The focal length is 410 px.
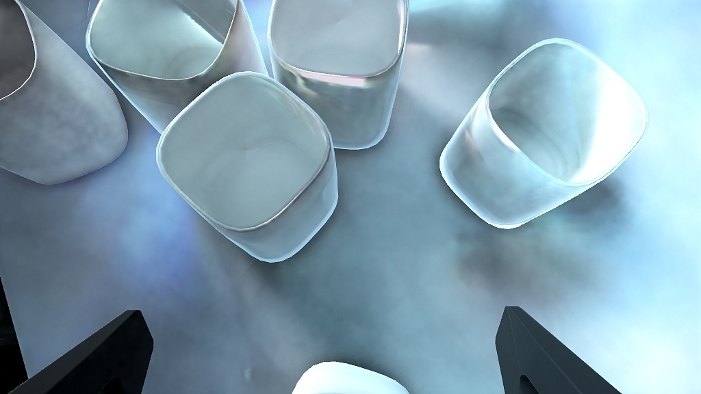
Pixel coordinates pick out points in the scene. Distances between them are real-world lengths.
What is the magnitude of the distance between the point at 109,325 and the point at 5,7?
230mm

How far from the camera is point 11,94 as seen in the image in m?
0.194

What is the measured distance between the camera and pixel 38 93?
0.668 feet

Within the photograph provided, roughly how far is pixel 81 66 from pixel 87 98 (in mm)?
26

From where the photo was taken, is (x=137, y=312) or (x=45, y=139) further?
(x=45, y=139)

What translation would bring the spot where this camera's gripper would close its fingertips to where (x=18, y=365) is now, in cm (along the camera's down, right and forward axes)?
(32.2, -68.9, 75.0)

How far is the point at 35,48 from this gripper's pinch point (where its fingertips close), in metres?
0.208

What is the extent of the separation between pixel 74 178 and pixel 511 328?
0.289 m

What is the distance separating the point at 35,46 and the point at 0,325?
0.640m

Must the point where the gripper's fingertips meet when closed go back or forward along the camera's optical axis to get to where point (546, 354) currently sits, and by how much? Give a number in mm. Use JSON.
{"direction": "back", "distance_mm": 25}

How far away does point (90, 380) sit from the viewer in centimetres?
8.1

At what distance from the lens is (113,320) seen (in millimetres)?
93

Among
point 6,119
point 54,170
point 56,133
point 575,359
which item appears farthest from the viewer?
point 54,170

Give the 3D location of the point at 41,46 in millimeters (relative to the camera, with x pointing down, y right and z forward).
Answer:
(-76, -157, 206)

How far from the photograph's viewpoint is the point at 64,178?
268mm

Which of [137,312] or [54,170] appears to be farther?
[54,170]

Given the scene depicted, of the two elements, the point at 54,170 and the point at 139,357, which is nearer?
the point at 139,357

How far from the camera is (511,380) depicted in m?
0.094

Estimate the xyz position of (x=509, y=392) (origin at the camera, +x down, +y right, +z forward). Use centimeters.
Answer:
(4.6, 3.7, 9.4)

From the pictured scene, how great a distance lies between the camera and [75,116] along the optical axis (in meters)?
0.230

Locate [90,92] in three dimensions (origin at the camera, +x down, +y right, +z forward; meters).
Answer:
(-0.062, -0.155, 0.242)

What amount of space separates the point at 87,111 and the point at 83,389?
207 mm

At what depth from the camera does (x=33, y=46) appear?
0.253 m

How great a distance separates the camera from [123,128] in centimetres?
27.7

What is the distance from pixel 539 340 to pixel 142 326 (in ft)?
0.301

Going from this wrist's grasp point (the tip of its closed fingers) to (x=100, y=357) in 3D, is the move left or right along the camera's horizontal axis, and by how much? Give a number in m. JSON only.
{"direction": "left", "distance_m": 0.044}

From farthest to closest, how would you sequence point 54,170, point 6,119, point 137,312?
point 54,170
point 6,119
point 137,312
